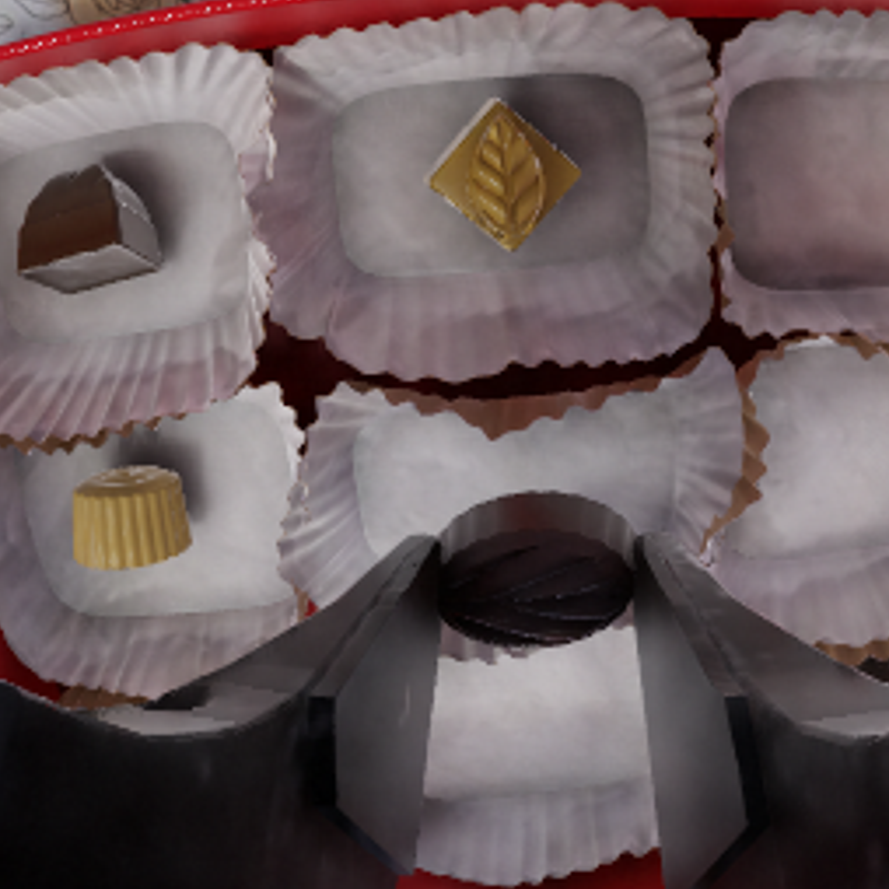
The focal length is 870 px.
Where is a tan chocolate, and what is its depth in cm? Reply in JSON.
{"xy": [131, 512], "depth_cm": 15.6}
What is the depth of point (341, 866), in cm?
8.8
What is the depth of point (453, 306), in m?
0.165
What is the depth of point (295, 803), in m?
0.074
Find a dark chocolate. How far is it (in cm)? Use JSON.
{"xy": [491, 589], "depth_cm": 13.6}
